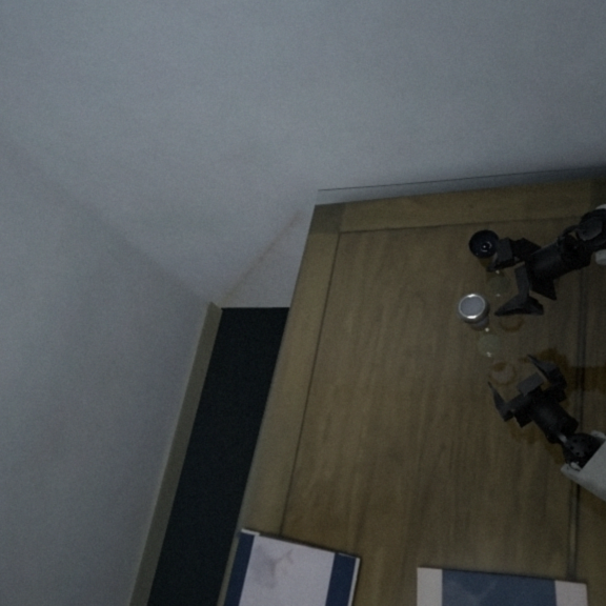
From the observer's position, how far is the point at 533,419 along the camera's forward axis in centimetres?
113.4

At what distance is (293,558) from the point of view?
1.308 meters

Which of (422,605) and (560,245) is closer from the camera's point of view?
(560,245)

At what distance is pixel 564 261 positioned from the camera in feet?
3.318

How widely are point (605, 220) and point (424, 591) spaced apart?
756 mm

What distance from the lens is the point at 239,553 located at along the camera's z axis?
1.364m

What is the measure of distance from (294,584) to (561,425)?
2.119 ft

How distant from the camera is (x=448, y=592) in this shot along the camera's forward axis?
115.1 cm

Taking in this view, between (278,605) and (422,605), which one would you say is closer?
(422,605)

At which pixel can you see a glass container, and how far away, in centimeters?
(482, 339), 126.4 centimeters

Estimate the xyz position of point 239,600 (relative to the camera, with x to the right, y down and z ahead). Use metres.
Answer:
(-0.141, 0.660, 1.316)

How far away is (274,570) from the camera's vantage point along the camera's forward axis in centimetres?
131.3

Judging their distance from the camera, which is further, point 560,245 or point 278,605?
point 278,605

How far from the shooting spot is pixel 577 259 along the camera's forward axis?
3.326 feet

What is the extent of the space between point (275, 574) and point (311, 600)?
10.2 cm

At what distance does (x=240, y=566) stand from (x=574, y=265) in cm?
94.3

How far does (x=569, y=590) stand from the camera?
3.522 feet

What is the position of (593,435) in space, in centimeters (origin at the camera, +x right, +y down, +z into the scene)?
(50.5, 23.1, 106.6)
